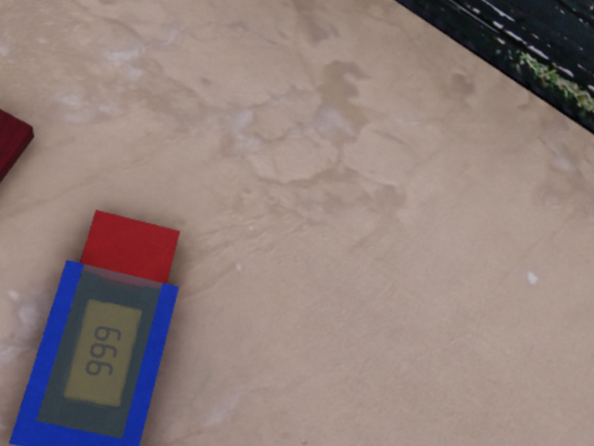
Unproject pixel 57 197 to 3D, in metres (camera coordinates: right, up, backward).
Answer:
(-0.105, 0.011, -0.361)

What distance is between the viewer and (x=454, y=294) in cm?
38.8

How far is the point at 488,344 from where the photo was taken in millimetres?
383

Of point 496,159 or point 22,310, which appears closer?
point 22,310

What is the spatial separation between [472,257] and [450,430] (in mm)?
84

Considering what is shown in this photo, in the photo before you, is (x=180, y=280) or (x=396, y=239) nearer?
(x=180, y=280)

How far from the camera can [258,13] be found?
1.376 ft

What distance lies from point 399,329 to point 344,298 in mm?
29

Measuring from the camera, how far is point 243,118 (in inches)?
15.59

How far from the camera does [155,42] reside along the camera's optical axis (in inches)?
15.74

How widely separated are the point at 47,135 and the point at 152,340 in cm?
11.1

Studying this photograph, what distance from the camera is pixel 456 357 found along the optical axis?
37.7 centimetres

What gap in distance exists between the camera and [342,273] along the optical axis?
37.9 centimetres

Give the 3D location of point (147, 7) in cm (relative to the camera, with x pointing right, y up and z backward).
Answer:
(-7.4, 10.6, -40.6)

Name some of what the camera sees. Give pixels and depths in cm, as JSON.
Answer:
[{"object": "sleeve", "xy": [102, 365], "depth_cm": 31.9}]

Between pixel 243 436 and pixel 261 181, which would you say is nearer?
pixel 243 436

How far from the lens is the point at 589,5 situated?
467 mm
